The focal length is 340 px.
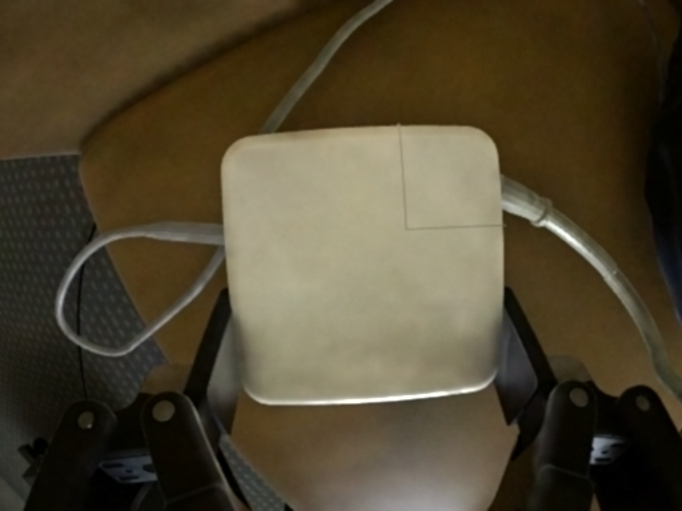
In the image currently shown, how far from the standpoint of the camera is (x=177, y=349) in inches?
6.15

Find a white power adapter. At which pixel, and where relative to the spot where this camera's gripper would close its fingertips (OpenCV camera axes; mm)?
(385, 229), offset (3, -18, -26)

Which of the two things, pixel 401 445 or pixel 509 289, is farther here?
pixel 401 445

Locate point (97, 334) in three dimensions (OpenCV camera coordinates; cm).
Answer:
(-53.5, 17.4, 61.2)

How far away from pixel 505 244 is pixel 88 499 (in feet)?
0.545

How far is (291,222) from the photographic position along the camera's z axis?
84 millimetres

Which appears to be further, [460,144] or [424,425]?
[424,425]

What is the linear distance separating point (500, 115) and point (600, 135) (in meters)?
0.061

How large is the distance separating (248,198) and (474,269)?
0.198 ft

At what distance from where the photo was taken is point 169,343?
6.19 inches

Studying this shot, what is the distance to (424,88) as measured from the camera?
0.130 m

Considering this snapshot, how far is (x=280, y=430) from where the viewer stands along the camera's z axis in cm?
16.2

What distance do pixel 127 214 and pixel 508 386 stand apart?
0.167m

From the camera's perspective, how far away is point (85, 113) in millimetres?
121

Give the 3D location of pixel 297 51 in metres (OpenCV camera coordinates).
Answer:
(-0.019, -0.091, 0.134)

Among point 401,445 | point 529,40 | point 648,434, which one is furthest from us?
point 401,445

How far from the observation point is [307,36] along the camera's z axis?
0.134m

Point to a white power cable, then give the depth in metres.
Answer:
(522, 200), 0.089 metres

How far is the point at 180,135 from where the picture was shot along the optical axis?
138mm
